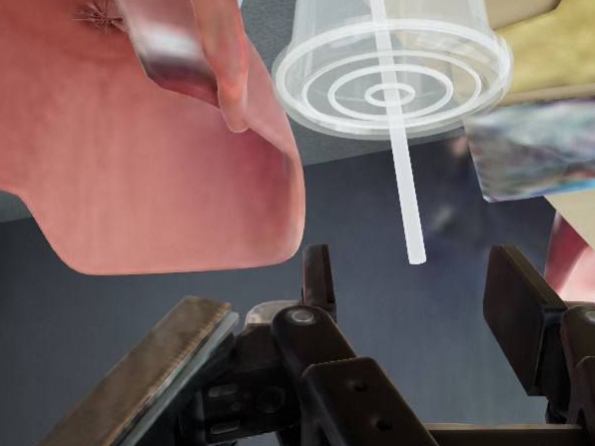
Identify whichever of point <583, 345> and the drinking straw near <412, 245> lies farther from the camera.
The drinking straw near <412, 245>
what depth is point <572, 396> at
10.6 cm
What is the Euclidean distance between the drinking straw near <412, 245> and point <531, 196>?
63.2 cm
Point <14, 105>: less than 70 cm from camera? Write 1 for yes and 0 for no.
0
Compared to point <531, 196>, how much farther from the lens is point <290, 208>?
20.8 cm
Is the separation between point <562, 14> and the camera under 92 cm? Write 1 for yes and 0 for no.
1
